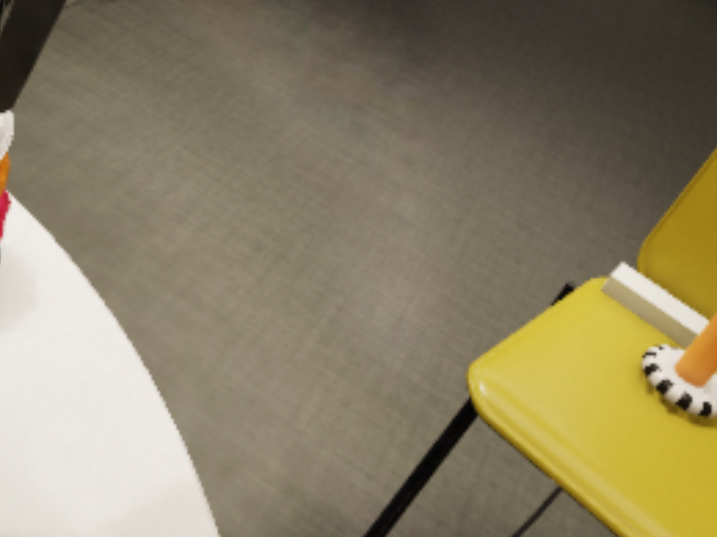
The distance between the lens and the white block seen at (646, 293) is 1.4 metres.
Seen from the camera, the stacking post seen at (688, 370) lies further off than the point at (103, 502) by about 0.8 metres.
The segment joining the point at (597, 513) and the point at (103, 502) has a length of 0.7 metres.
